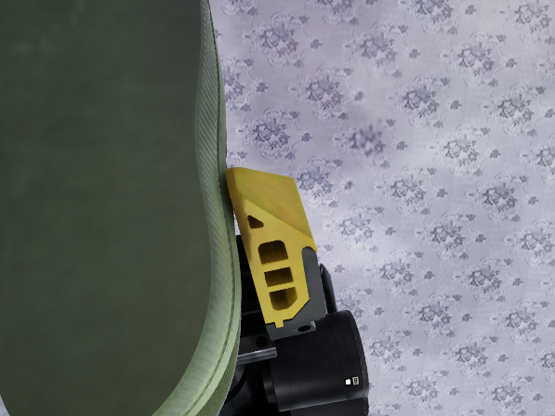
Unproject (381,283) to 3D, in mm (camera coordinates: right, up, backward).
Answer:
(145, -114, -665)

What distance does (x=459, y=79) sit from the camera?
662 mm

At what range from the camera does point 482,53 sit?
0.663 m

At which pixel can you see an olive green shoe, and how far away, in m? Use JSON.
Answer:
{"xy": [151, 276], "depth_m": 0.127}

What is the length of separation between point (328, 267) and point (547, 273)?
1.033 feet

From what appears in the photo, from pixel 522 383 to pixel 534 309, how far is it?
4.54 inches

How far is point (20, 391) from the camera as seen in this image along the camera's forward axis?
114 mm

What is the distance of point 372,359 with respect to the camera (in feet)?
2.195

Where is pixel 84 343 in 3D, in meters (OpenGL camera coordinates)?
(-0.053, -0.038, -0.120)

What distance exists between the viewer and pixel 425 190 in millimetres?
665

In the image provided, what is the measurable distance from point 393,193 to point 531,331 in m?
0.295

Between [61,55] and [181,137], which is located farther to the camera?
[61,55]

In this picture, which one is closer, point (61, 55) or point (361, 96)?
point (61, 55)

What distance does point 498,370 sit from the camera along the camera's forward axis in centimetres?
68.9

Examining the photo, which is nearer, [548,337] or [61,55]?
[61,55]

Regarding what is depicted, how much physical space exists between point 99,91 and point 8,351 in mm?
89

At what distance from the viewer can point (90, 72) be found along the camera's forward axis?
6.48 inches

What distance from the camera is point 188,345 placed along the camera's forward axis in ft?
0.384
